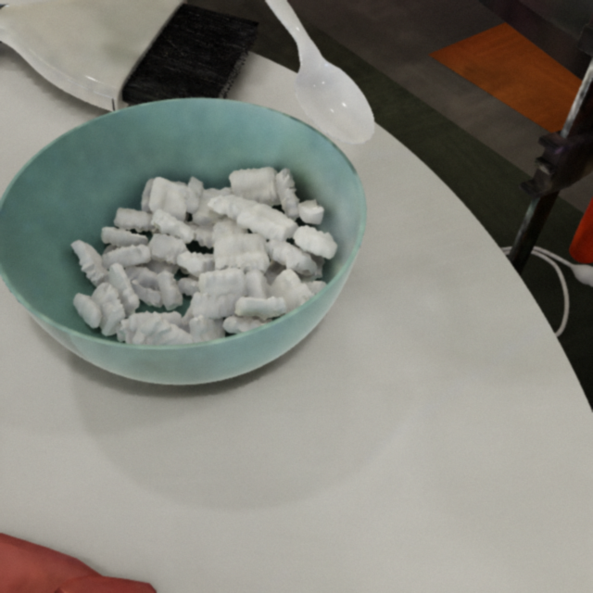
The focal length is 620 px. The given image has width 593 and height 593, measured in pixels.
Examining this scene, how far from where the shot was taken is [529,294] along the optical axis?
349 mm

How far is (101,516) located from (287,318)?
0.387 feet

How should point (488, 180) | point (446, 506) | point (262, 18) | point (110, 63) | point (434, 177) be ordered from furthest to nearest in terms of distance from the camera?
point (262, 18)
point (488, 180)
point (110, 63)
point (434, 177)
point (446, 506)

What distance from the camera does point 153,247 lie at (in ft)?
1.106

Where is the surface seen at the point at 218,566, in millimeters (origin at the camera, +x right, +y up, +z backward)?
(-32, -110, -254)

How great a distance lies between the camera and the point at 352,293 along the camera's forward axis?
0.348m

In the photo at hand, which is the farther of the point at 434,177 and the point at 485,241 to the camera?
the point at 434,177

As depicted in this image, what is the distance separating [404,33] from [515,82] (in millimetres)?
407

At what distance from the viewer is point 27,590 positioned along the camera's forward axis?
0.663ft

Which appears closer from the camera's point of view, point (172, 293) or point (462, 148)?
point (172, 293)

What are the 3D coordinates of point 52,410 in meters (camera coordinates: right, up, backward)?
(-0.117, -0.054, -0.299)

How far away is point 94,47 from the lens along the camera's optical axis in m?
0.447

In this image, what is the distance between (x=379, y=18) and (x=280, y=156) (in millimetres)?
1949

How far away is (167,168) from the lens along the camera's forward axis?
1.203 ft

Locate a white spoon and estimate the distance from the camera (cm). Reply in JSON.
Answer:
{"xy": [334, 88], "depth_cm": 29.2}

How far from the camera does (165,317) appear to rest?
306 millimetres

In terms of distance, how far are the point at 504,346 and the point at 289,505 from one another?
140 mm

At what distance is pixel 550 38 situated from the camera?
0.384 meters
